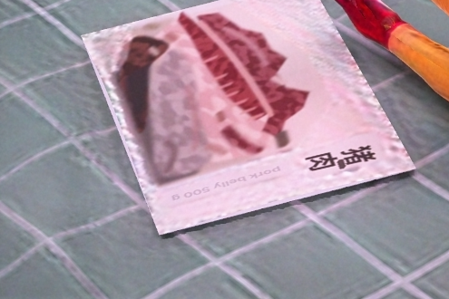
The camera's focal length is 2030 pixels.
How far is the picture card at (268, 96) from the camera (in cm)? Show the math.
Real size: about 9.0 cm
Edge pixels: (119, 135), (361, 73)
Apparent size = sqrt((361 - 119)^2 + (135 - 73)^2) = 250 px
Depth = focal length * real size / apparent size = 2030 * 9.0 / 250 = 73.1 cm
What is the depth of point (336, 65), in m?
0.742
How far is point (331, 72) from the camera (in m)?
0.739
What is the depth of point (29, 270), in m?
0.659
